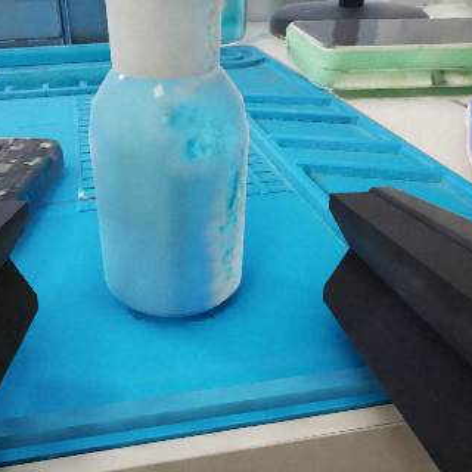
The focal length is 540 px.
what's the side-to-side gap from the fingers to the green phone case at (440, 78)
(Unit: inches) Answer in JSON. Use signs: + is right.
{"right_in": 5.1}
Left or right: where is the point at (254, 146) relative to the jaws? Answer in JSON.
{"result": "right"}
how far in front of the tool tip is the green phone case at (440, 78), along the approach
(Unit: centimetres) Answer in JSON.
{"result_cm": 16.4}
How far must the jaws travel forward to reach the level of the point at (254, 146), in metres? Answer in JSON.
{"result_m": 0.103}
